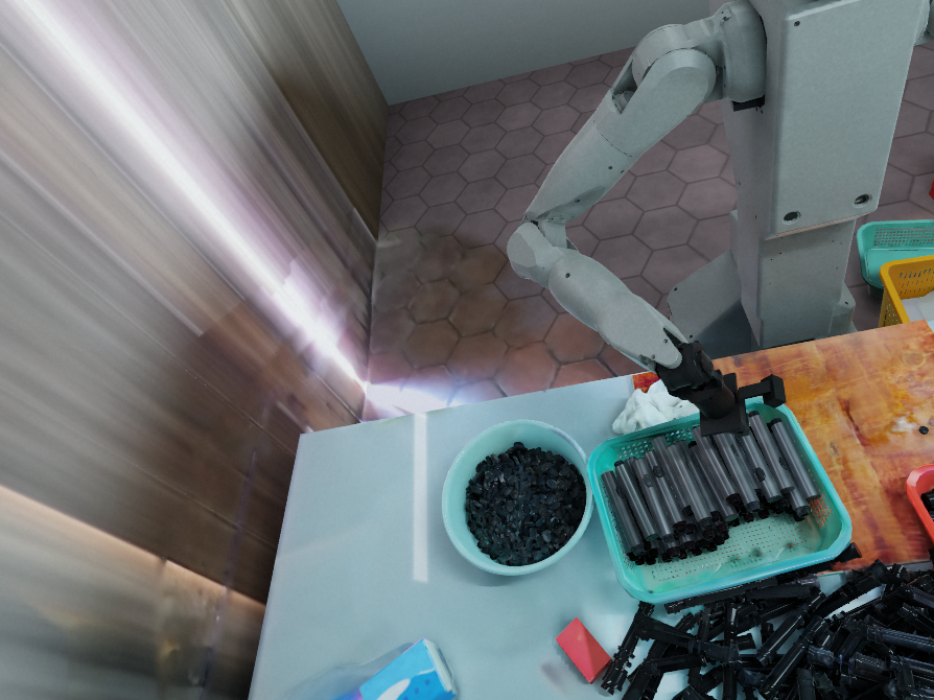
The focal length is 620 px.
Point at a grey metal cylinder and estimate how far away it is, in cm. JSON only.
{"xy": [692, 455], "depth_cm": 115.1}
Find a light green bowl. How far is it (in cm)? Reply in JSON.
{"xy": [541, 430], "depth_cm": 129.0}
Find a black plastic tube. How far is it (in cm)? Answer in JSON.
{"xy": [822, 653], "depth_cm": 92.2}
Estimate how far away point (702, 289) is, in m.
1.808
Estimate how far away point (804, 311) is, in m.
1.414
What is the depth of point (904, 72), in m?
0.902
